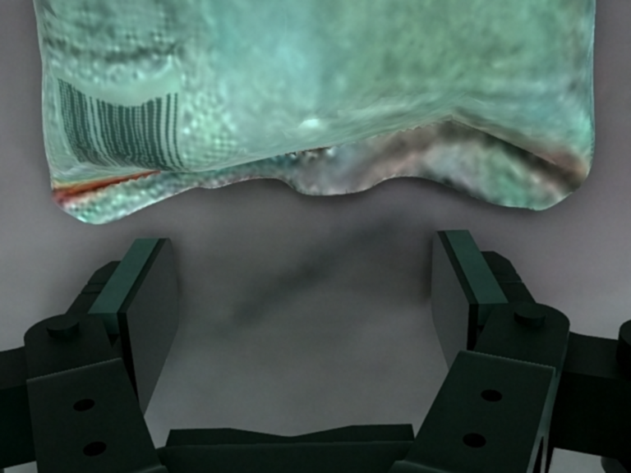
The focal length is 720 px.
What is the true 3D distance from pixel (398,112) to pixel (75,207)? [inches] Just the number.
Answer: 3.0
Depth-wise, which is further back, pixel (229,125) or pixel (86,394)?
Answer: pixel (229,125)
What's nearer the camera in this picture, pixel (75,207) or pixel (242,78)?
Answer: pixel (242,78)
